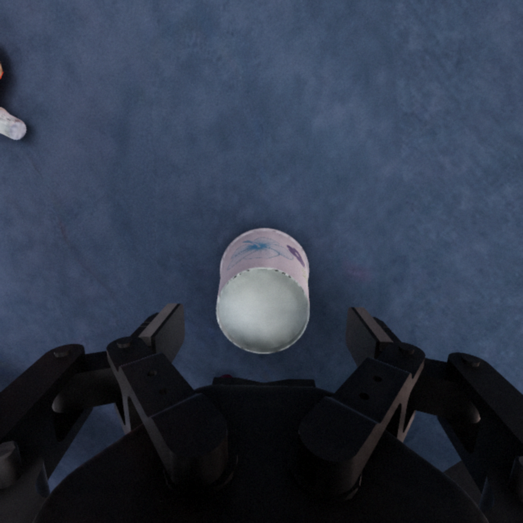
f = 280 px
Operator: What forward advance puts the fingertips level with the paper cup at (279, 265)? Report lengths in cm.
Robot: 0.9
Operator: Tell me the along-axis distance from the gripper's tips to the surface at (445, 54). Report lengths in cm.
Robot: 8.5
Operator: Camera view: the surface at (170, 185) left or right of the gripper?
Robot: left
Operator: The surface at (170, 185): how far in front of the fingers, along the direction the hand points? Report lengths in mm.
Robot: 85
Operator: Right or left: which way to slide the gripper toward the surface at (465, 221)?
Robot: right
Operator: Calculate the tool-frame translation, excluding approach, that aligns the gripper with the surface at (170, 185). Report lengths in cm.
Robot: left 7.5, then up 7.1
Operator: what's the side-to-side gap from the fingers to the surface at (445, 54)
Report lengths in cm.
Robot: right 12.5
